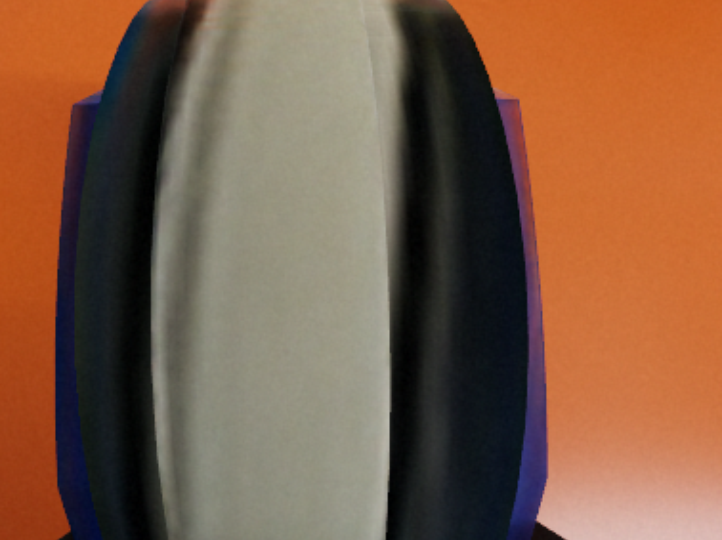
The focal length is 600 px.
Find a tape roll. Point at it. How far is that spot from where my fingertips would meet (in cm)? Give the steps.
Where the fingertips would meet: pixel (303, 522), depth ≈ 10.2 cm
Tape roll: pixel (312, 105), depth ≈ 3.3 cm
Forward = object depth - fingertip depth = 3.3 - 10.2 = -6.9 cm
Right of the fingertips ≈ 0.2 cm
Down from the fingertips ≈ -6.1 cm
Distance = √(forward² + right² + down²) = √((-6.9)² + 0.2² + (-6.1)²) = 9.2 cm
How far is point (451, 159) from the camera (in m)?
0.037
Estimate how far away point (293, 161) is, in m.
0.032
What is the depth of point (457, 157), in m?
0.037
